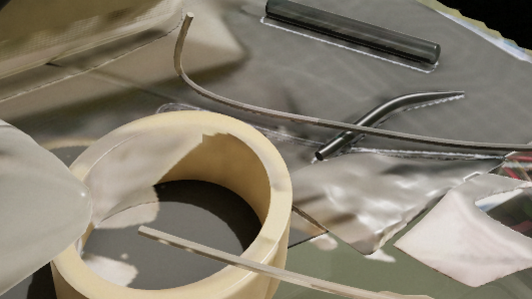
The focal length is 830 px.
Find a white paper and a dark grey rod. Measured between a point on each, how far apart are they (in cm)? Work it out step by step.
White paper: pixel (454, 243), depth ≈ 32.8 cm
Dark grey rod: pixel (399, 42), depth ≈ 41.9 cm
Gap across the image ≈ 9.2 cm
Depth gap = 41.9 - 32.8 = 9.1 cm
Straight-line distance = sqrt(gap across the image^2 + depth gap^2) = sqrt(9.2^2 + 9.1^2) = 12.9 cm
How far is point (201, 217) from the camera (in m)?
0.338
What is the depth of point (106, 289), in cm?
27.1
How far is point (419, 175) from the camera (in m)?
0.357
